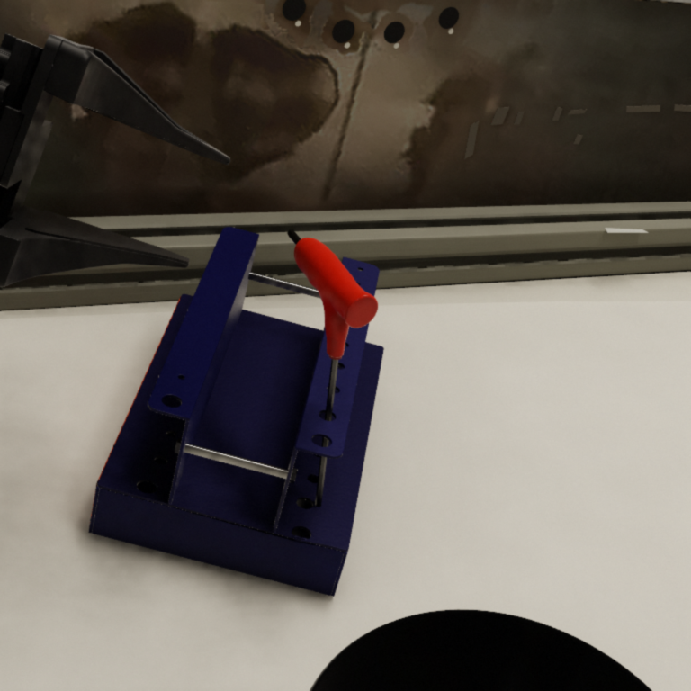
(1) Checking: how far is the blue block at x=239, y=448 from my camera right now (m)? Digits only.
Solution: 0.687
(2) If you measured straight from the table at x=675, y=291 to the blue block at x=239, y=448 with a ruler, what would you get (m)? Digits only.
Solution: 0.460
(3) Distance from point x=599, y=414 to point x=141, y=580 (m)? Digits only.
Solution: 0.340
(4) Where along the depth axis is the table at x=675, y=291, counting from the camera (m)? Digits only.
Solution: 1.023
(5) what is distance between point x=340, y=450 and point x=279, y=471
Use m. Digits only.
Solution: 0.032
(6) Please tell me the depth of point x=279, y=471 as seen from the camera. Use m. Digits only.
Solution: 0.631
